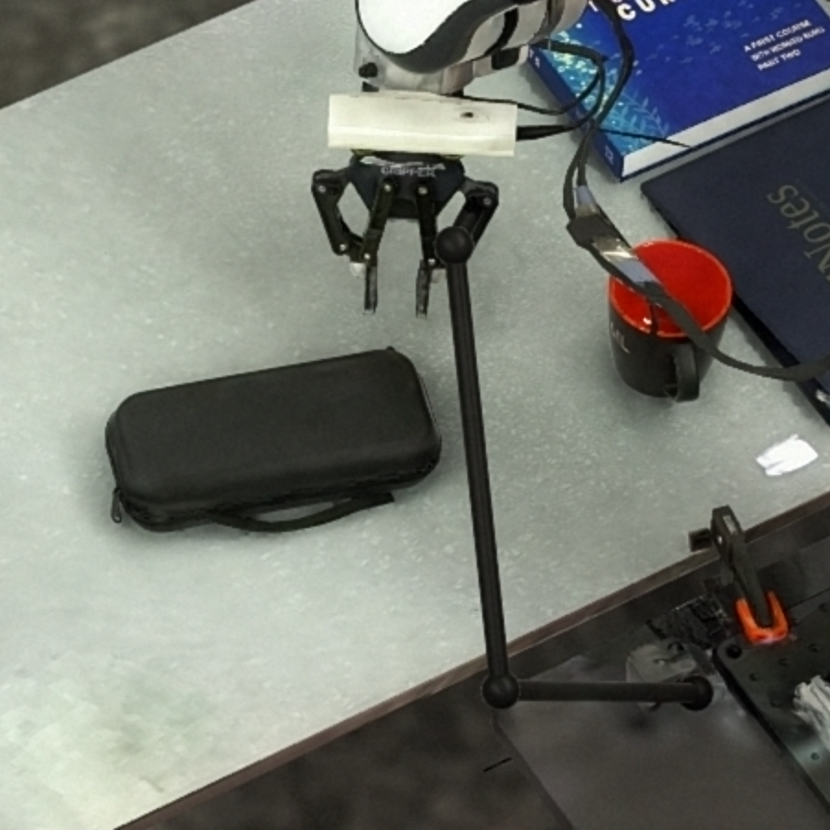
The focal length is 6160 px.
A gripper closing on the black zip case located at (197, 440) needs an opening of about 0.12 m.
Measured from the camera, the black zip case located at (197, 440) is 4.40 m away.
